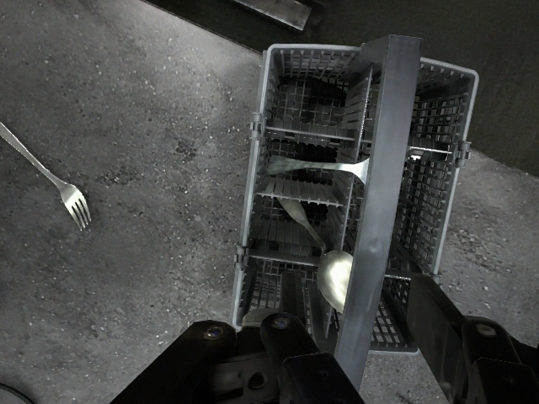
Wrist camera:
> By how much should the gripper move forward to bring its tips level with the silver fork at 66,189 (centimetres)?
27.2 cm
> Determine the lateral and vertical displacement of the end effector required to align it with the utensil holder at 381,204 in the tool frame. I need it in centimetres.
right: 2.2 cm and up: 2.3 cm
> Does the silver fork at 66,189 appear on the left or right relative to the tool tip?
left
> Do you know how far the fingertips are from point 240,141 (centimetres)?
28.5 cm
> Give the end-effector-frame move to point 40,93, all three parts. I need it in centimetres.
left: 27.1 cm, up: 7.8 cm and forward: 28.2 cm
> Give the end-effector-frame move to point 52,87, all three parts. I need it in centimetres.
left: 25.8 cm, up: 8.4 cm and forward: 28.3 cm
> how far forward along the gripper's pointing direction is the utensil holder at 381,204 relative to the finger tips
I need it in centimetres.
5.3 cm
